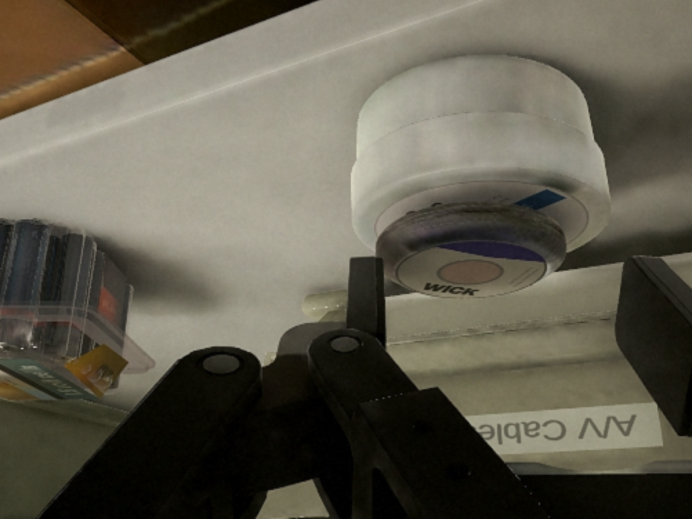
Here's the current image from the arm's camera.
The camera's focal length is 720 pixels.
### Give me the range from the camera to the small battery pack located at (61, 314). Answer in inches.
8.5 in

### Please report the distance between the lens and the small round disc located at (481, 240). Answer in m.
0.147 m

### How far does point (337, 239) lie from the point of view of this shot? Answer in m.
0.245 m

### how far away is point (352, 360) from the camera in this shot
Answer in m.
0.110 m

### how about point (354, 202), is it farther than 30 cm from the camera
no

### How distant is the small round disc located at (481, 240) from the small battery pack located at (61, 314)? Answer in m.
0.133 m

